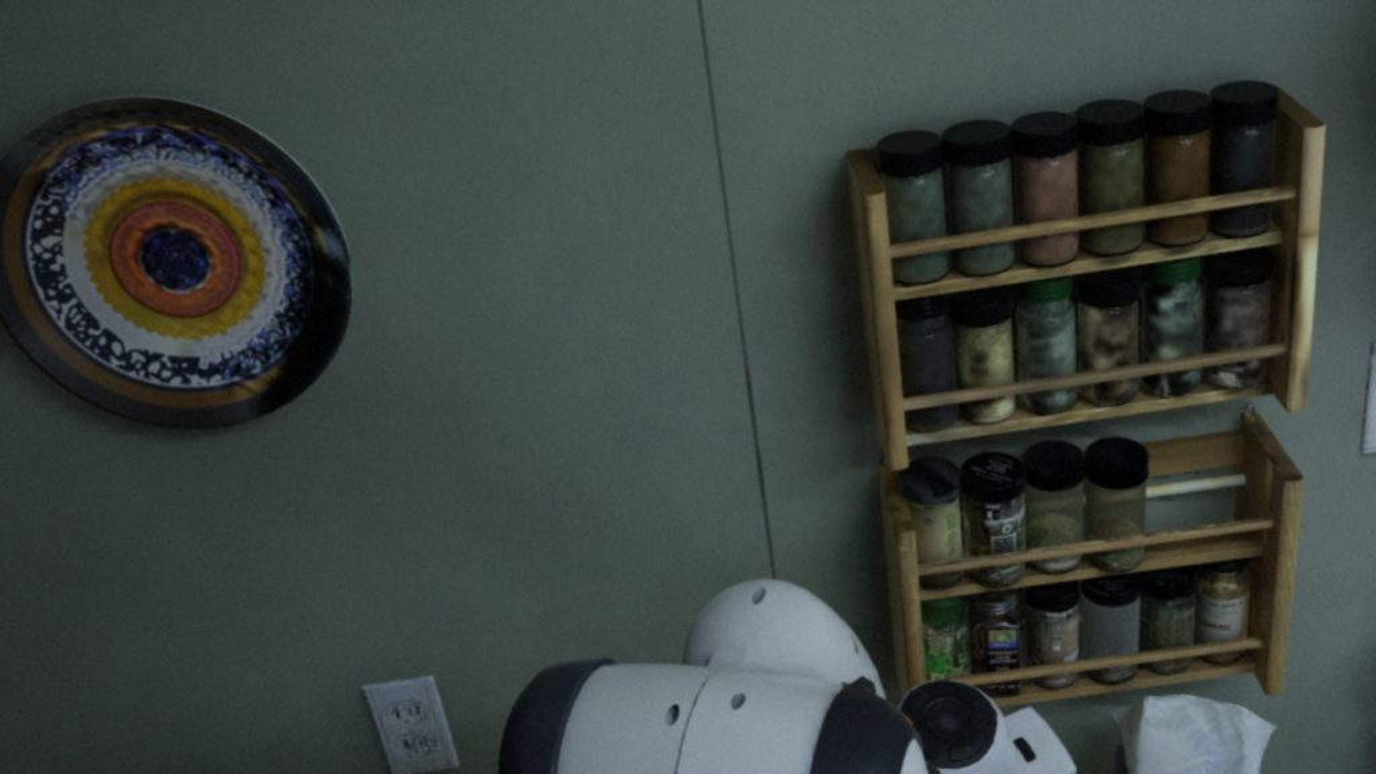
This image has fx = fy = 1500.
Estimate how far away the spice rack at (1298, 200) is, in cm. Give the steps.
Real size ≈ 33.5 cm
Edge pixels: (861, 311), (1318, 244)
Size in the image = √((1318 - 861)² + (311 - 244)²) = 462 px
Depth = focal length × real size / size in the image = 1500 × 33.5 / 462 = 108.8 cm
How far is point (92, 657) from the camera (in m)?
1.357
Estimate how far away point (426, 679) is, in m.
1.381
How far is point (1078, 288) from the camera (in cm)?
115.2
